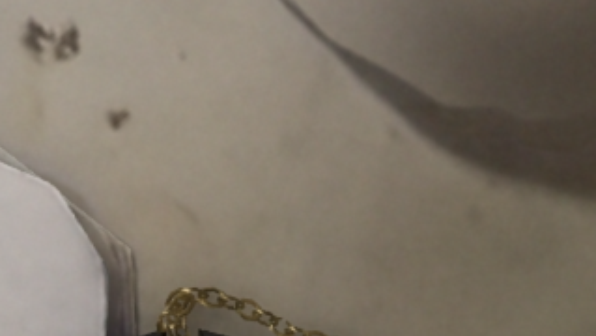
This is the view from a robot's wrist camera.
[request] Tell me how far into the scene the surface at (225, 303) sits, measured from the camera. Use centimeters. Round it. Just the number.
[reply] 11
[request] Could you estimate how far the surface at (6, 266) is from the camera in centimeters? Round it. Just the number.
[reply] 9
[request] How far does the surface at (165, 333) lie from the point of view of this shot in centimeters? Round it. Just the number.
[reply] 10
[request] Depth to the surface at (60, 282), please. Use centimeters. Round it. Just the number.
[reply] 9
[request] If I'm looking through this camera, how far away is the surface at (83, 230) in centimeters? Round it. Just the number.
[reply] 9
